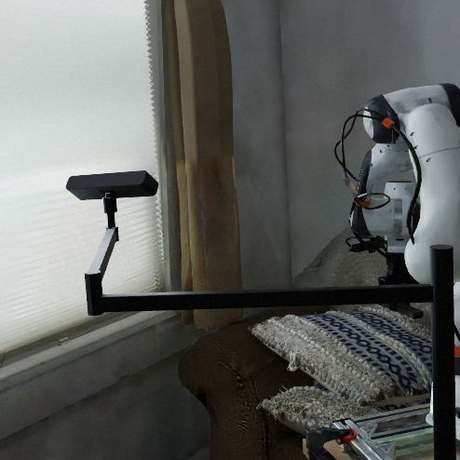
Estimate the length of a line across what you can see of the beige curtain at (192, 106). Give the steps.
Real size: about 18.3 cm
Edge pixels: (170, 108), (232, 104)
Size in pixels = sqrt((232 - 170)^2 + (108 - 104)^2) = 62 px
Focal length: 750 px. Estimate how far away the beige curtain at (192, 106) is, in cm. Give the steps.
Depth = focal length * real size / size in pixels = 750 * 18.3 / 62 = 221.4 cm
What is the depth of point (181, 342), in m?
2.376
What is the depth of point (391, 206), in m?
1.895
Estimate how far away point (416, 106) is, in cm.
155.3
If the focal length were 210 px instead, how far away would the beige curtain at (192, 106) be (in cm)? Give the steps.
Depth = focal length * real size / size in pixels = 210 * 18.3 / 62 = 62.0 cm
